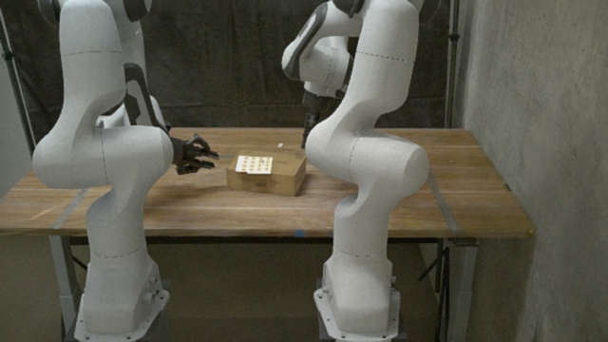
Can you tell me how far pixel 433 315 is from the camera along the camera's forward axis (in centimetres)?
264.2

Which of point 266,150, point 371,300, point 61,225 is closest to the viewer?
point 371,300

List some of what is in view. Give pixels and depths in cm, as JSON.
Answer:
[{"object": "brown cardboard box", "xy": [286, 170], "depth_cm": 175.6}]

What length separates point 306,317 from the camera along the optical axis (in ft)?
8.613

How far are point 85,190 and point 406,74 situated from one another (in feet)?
3.605

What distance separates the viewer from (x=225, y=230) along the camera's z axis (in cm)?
159.8

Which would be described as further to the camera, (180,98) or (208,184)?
(180,98)

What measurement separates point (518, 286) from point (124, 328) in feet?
3.629

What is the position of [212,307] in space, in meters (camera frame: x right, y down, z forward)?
(-0.405, 0.602, 2.687)

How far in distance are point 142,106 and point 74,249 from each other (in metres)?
1.945

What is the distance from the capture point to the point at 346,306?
1.193m

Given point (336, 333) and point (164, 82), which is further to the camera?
point (164, 82)

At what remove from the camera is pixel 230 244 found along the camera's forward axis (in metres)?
3.156

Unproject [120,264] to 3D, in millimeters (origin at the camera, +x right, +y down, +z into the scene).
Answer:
(-367, 187, 1215)

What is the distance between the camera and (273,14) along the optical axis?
2.103 metres

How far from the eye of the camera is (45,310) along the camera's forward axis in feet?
8.733

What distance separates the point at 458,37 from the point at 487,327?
1.005 m

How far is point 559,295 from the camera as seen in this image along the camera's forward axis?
1.466 metres
